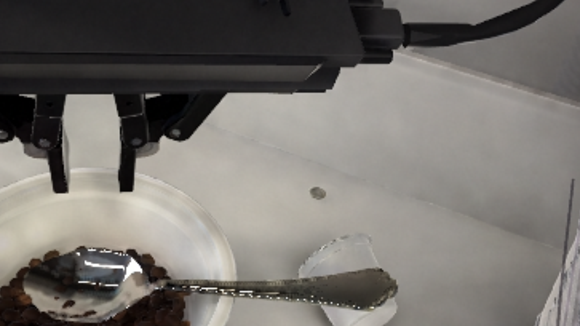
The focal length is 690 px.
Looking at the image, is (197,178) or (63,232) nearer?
(63,232)

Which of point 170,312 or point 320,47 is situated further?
point 170,312

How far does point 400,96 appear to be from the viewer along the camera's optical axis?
0.474 meters

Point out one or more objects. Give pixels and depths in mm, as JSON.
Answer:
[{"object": "silver spoon", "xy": [101, 266], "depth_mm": 391}]

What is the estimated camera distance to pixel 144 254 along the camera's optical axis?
406mm

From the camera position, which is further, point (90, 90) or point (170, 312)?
point (170, 312)

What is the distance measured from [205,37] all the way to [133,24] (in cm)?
1.8

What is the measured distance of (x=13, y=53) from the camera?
16.1 cm

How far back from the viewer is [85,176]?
39.8 centimetres

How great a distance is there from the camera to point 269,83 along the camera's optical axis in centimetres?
19.0

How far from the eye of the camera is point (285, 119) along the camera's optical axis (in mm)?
519

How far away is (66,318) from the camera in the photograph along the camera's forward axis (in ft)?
1.178

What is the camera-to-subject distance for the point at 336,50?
18.4cm

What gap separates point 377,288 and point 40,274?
194 mm

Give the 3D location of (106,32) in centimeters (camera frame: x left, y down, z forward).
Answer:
(4.6, -3.2, 16.9)

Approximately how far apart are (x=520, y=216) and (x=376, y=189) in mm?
101

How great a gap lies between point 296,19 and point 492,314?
0.319m

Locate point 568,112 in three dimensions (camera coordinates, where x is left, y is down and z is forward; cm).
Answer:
(-17.1, -3.1, 44.0)
